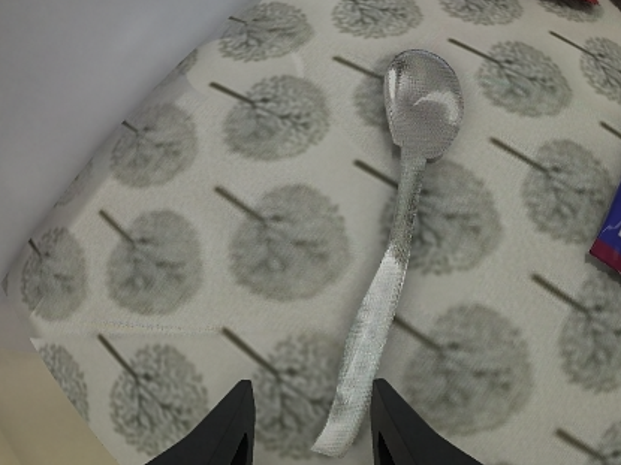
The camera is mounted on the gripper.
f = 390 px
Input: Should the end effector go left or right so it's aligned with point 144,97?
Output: Left
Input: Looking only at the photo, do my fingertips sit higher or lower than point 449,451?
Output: Higher
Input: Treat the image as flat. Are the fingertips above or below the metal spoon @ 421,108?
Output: Below
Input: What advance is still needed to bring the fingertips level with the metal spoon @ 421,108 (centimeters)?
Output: 9.6 centimeters
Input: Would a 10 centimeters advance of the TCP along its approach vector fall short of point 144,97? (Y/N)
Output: Y
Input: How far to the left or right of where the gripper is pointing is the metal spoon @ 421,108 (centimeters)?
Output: 5.0 centimeters to the right
